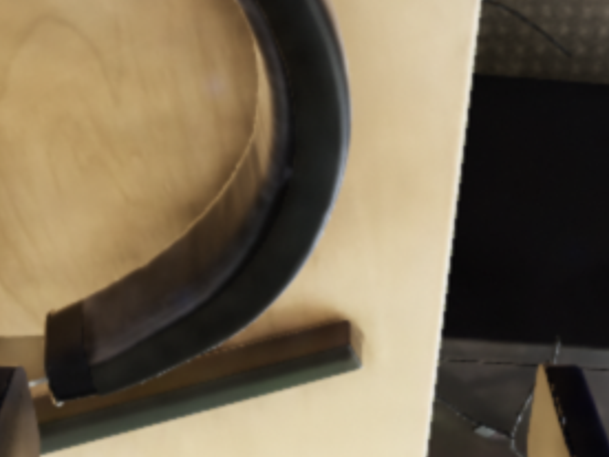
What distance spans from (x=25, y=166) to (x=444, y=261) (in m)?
0.149

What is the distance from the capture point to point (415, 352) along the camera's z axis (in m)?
0.355

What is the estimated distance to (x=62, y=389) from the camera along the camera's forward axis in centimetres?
28.9

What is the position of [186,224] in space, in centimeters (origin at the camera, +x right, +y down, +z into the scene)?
(-4.1, -0.2, 31.4)

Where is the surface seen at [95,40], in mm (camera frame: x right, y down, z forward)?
(-62, -56, 266)

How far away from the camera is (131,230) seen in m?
0.317

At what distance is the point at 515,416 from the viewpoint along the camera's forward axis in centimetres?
86.7

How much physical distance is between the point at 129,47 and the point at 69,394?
0.367 ft

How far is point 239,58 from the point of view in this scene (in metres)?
0.268

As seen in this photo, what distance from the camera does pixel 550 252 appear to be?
888 mm

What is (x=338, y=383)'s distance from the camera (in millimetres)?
369

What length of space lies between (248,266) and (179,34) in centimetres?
7.2

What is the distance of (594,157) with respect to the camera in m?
1.008

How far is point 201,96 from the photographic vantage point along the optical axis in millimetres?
278

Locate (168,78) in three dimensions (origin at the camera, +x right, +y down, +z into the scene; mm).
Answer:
(-42, -46, 274)
